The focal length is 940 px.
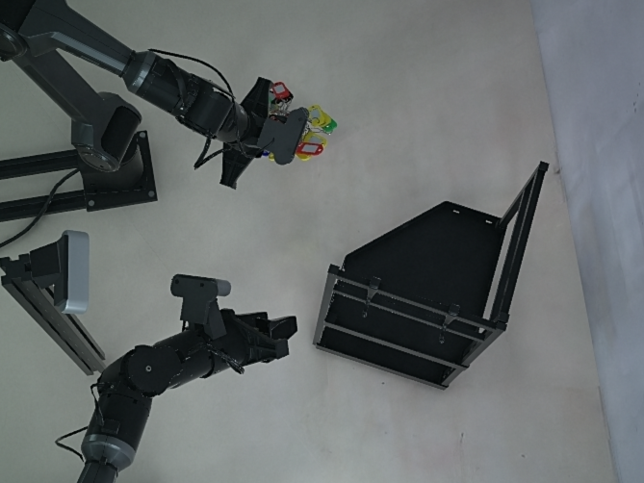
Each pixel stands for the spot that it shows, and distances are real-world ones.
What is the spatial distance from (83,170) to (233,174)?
248 mm

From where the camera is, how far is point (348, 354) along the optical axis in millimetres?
1432

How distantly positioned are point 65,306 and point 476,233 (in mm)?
626

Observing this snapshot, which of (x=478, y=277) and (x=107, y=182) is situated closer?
(x=478, y=277)

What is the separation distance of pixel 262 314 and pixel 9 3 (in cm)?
48.5

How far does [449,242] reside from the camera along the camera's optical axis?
133.8 centimetres

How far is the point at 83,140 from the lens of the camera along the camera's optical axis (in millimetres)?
1323

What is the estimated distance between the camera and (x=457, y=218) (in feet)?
4.432

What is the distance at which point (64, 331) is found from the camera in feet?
3.769

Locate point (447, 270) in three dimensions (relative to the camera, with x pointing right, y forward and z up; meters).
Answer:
(0.177, 1.324, -0.042)

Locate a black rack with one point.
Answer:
(427, 325)

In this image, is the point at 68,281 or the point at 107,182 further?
the point at 107,182

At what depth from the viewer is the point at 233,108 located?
3.934 feet

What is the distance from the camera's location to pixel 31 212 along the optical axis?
4.828 feet

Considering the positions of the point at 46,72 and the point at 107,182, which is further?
the point at 107,182

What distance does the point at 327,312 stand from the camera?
1275 mm

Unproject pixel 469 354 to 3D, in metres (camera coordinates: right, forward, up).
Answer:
(0.191, 1.213, -0.147)

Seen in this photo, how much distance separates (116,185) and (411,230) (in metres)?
0.471
